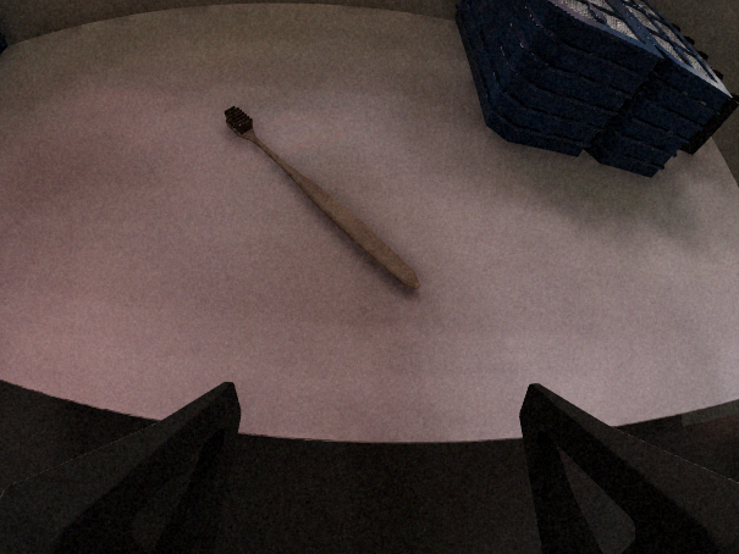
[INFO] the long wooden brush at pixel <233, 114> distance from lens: 0.23 m
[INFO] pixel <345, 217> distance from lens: 0.21 m
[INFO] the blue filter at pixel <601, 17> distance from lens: 0.17 m
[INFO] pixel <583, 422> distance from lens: 0.08 m
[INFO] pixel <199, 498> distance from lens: 0.09 m
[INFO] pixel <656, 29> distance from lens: 0.21 m
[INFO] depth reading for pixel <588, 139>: 0.25 m
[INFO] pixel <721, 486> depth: 0.04 m
